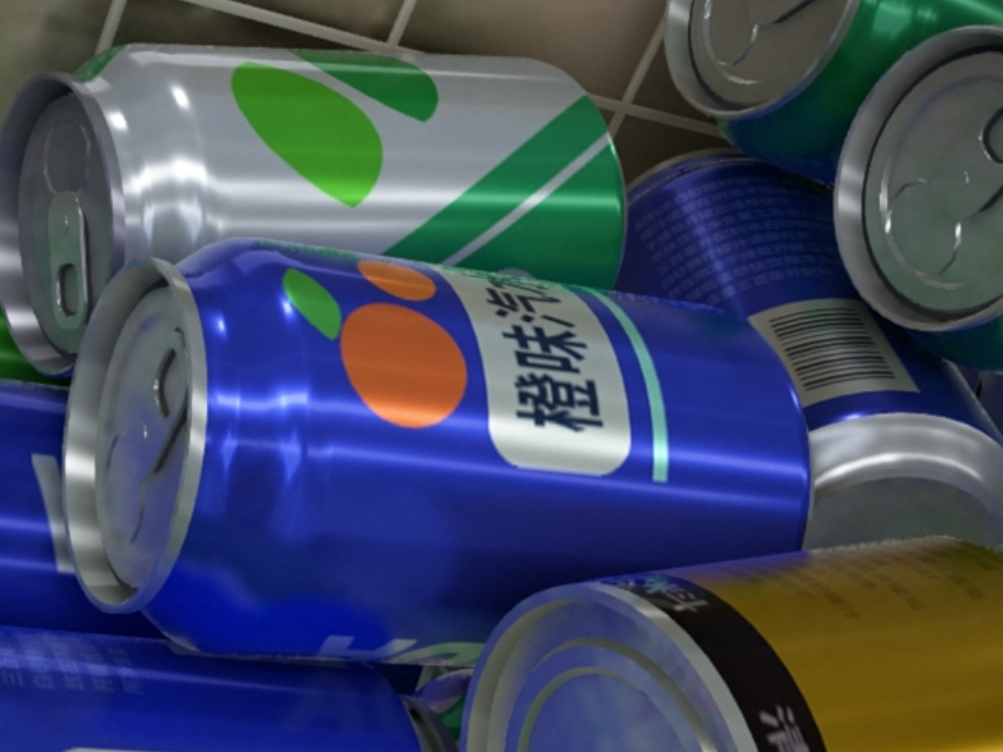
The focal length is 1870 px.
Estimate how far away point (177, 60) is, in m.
0.331
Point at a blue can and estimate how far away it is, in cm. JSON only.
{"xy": [262, 411], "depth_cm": 26.7}
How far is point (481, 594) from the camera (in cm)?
28.5
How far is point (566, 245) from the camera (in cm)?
35.8
